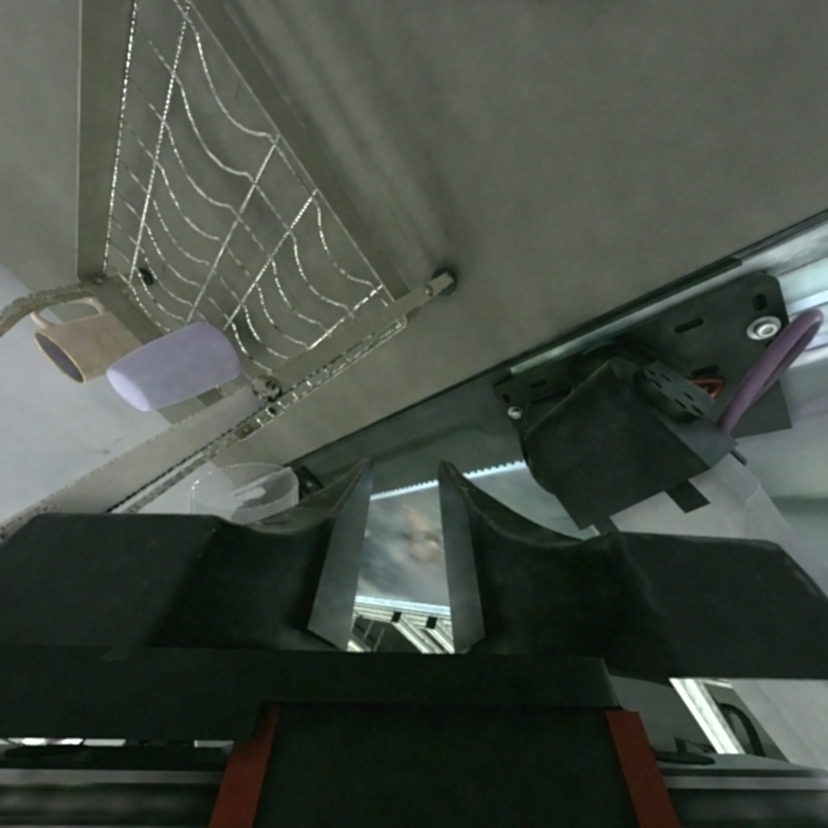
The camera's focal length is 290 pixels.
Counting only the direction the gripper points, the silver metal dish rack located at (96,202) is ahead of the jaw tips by 27.9 centimeters.
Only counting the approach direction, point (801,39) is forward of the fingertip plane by 15.1 centimeters.
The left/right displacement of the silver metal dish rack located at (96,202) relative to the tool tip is 32.8 centimeters left.
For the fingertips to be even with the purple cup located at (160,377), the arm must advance 15.1 centimeters.
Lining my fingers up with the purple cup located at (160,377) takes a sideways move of 26.4 centimeters left.
